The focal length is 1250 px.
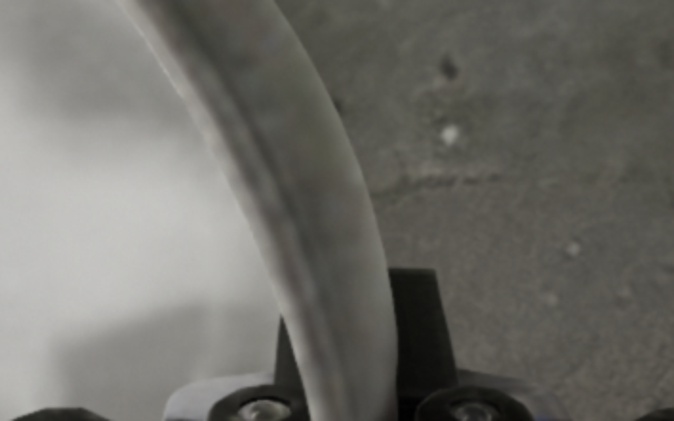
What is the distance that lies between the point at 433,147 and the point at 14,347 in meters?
0.086

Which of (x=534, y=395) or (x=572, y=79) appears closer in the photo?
(x=534, y=395)

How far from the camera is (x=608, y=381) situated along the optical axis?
0.817ft

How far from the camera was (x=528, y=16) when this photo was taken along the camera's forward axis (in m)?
0.226

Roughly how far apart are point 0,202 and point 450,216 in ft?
0.291

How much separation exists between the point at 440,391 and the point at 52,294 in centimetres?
8.7

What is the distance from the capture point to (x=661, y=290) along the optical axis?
0.789 ft

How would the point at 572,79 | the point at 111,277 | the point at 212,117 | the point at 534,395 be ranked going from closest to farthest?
1. the point at 212,117
2. the point at 534,395
3. the point at 111,277
4. the point at 572,79

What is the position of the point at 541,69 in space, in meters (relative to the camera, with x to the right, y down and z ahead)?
(0.038, -0.026, 0.229)

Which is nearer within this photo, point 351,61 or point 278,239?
point 278,239

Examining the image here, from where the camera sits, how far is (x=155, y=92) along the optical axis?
176 millimetres

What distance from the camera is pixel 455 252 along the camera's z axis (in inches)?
9.63

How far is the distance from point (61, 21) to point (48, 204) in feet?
0.095

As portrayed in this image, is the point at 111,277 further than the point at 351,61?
No

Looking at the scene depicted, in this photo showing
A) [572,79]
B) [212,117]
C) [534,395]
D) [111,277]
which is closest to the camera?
[212,117]

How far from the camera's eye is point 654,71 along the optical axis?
226 mm

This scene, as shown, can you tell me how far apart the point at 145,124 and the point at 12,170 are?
0.026 metres

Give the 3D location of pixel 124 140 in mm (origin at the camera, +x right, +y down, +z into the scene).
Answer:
(-31, -10, 181)

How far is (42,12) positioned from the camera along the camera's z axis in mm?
179

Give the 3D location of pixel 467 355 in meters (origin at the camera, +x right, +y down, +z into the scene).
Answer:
(0.026, 0.029, 0.252)

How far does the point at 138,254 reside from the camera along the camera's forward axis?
0.613 ft

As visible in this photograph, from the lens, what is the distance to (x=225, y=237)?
0.179 m

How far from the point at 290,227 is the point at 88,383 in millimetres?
99
